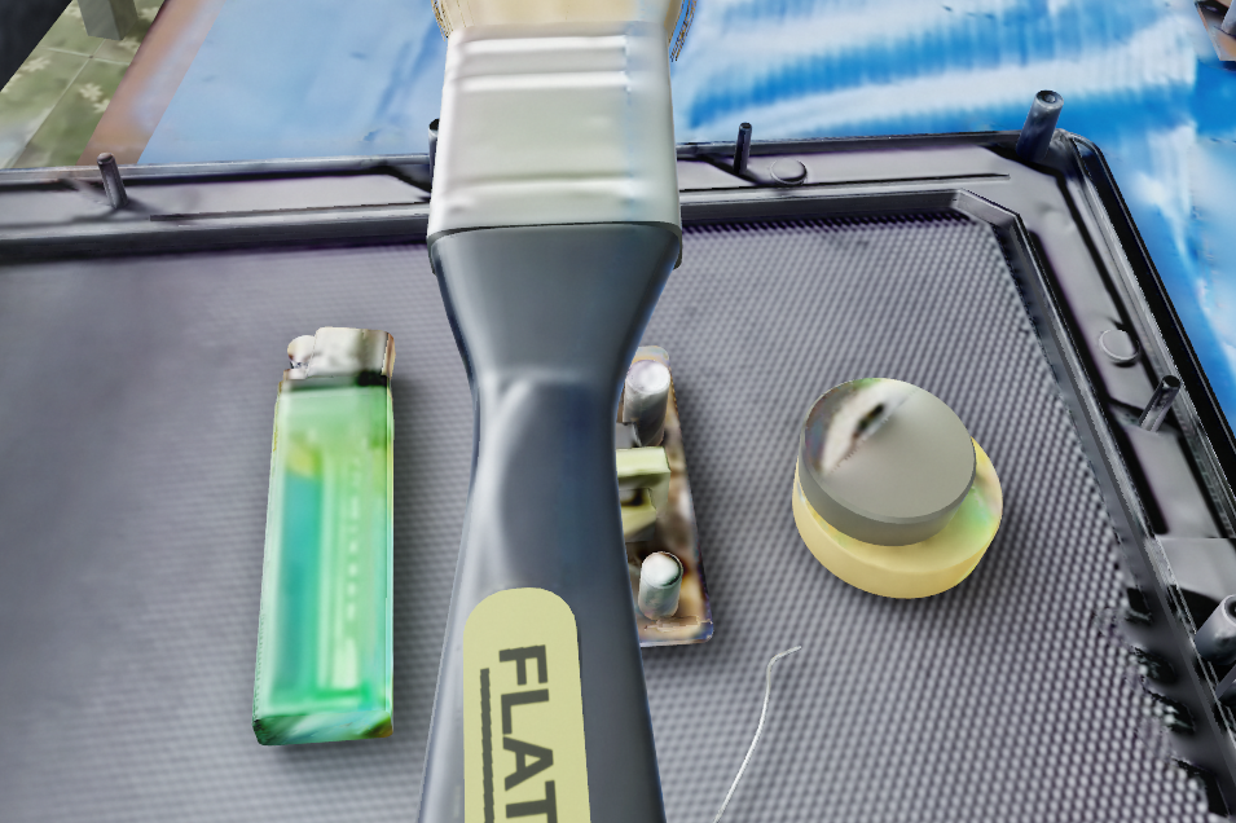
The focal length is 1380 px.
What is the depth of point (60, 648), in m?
0.252
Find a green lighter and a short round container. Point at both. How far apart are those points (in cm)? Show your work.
Green lighter: at (313, 471), depth ≈ 26.2 cm
Short round container: at (885, 488), depth ≈ 25.0 cm
Difference in the image plane ≈ 10.6 cm
Depth difference = 26.2 - 25.0 = 1.2 cm
Distance = sqrt(difference in the image plane^2 + depth difference^2) = sqrt(10.6^2 + 1.2^2) = 10.7 cm
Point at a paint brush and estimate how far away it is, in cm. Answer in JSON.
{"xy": [527, 162], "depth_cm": 14.9}
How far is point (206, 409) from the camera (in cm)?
28.8
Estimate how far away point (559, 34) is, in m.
0.164
